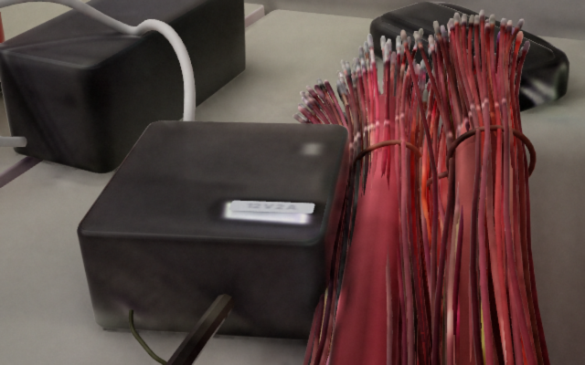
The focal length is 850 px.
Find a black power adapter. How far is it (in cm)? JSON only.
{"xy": [145, 227], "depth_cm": 24.7}
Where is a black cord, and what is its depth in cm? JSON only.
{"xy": [188, 355], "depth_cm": 21.1}
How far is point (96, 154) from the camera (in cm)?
35.0
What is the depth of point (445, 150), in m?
0.31
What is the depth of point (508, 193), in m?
0.22
